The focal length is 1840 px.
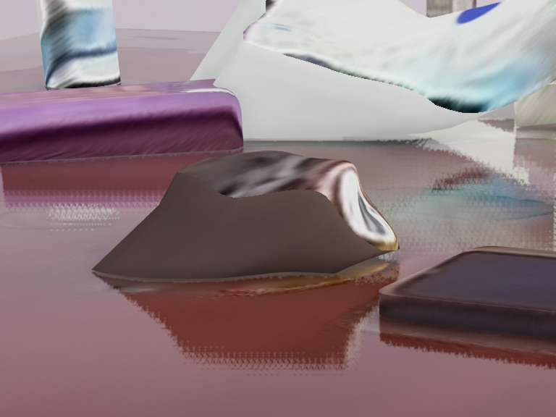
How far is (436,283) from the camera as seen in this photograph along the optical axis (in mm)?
589

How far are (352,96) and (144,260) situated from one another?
260 millimetres

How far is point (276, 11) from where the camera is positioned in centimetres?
90.8

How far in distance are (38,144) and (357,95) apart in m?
0.153

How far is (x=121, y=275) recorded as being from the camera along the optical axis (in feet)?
2.107

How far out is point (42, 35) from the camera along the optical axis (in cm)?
108.8

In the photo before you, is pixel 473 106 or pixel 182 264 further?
pixel 473 106

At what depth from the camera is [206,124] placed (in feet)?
2.849

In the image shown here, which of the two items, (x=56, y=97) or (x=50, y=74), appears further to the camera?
(x=50, y=74)

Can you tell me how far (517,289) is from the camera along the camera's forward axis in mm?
578

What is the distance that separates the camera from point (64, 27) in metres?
1.076

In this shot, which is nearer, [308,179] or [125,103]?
[308,179]

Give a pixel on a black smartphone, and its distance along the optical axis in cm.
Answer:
[492, 275], 59.7 cm

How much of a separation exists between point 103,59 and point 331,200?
0.485 meters

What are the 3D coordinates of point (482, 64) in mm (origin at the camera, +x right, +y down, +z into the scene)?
(97, -68, 873)

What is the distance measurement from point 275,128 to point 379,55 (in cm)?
6.4

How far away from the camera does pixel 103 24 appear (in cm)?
108.4

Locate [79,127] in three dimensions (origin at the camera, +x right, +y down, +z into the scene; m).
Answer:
(-0.093, -0.038, 0.860)

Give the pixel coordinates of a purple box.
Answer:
(138, 111)
